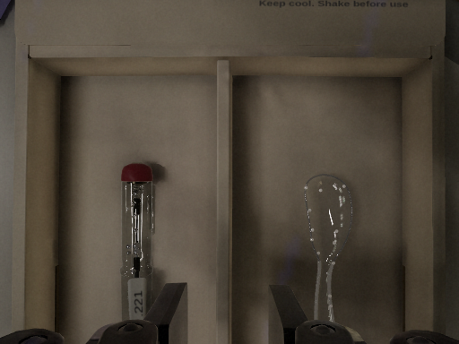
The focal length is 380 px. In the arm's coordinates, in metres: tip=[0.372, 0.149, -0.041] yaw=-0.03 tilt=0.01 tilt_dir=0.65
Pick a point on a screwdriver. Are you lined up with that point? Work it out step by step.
Screwdriver: at (136, 218)
Where the gripper would land: (227, 284)
Offset right in the picture ~ -0.041 m
Offset up in the picture ~ 0.028 m
Picture right, in the arm's axes = (cos(yaw), sin(yaw)) = (cos(-0.03), sin(-0.03)) = (1.000, -0.030)
Picture up, in the arm's axes = (-sin(yaw), cos(yaw)) = (0.030, 1.000)
Move = offset right * picture right + offset up * picture up = -0.041 * (1.000, -0.030) + 0.028 * (0.030, 1.000) = (-0.040, 0.029) m
Target = tip + move = (0.372, 0.149) + (-0.040, 0.029) = (0.332, 0.178) m
Distance to move = sqrt((-0.040)**2 + 0.029**2) = 0.049 m
Lined up (within 0.02 m)? 0.049 >= 0.02, so no
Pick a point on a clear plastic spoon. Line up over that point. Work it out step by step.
Clear plastic spoon: at (328, 226)
Where the gripper would land: (227, 284)
Offset right in the picture ~ 0.049 m
Offset up in the picture ~ 0.022 m
Picture right, in the arm's axes = (cos(yaw), sin(yaw)) = (cos(-0.03), sin(-0.03)) = (1.000, -0.030)
Picture up, in the arm's axes = (-sin(yaw), cos(yaw)) = (0.030, 1.000)
Move = offset right * picture right + offset up * picture up = 0.049 * (1.000, -0.030) + 0.022 * (0.030, 1.000) = (0.050, 0.021) m
Target = tip + move = (0.372, 0.149) + (0.050, 0.021) = (0.422, 0.170) m
Distance to move = sqrt(0.050**2 + 0.021**2) = 0.054 m
Lined up to begin with (within 0.02 m)? 0.054 >= 0.02, so no
